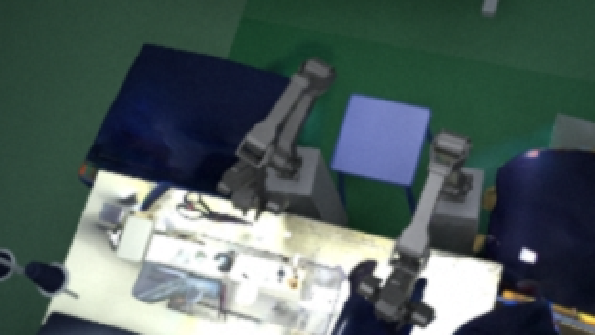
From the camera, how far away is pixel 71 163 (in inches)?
130.66

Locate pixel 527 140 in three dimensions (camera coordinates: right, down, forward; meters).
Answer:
(0.823, -0.096, 3.028)

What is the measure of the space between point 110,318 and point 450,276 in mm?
935

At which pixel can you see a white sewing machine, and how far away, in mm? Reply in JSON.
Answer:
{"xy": [182, 268], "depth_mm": 2131}

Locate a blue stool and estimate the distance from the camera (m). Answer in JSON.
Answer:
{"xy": [395, 127], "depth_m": 2.667}

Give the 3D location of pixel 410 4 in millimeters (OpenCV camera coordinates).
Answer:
(437, -629, 3297)

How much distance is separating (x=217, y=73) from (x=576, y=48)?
134.6 centimetres

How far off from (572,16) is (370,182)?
3.236 ft

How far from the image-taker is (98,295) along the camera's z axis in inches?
92.97

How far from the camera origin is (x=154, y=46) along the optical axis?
2.846 metres

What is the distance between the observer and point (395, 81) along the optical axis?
125.89 inches

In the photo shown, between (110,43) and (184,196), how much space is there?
1.296m

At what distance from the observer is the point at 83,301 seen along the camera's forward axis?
93.06 inches

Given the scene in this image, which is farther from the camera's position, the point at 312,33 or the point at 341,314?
the point at 312,33

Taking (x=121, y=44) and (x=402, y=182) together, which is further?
(x=121, y=44)

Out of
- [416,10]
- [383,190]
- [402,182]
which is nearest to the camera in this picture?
[402,182]

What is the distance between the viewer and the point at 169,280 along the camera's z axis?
2.130m

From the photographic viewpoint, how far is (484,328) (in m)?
2.134

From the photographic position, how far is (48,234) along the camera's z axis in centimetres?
323.2
